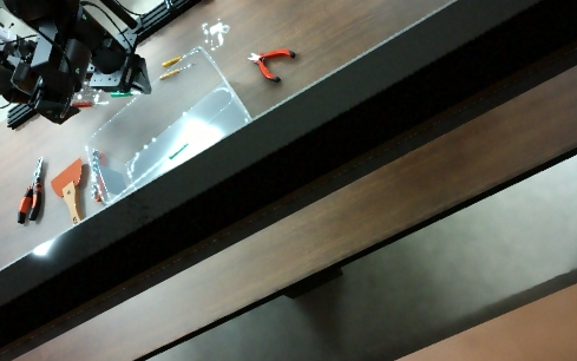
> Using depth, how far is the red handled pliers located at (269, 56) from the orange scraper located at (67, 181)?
About 542mm
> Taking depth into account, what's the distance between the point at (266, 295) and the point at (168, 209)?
About 407mm
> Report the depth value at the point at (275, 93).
About 934mm
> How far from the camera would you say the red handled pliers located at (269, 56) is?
About 966mm
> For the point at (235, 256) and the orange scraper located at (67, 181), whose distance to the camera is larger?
The orange scraper located at (67, 181)
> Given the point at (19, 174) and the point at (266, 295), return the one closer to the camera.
The point at (266, 295)
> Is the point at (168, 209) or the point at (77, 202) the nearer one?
The point at (168, 209)
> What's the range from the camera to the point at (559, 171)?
About 1353mm
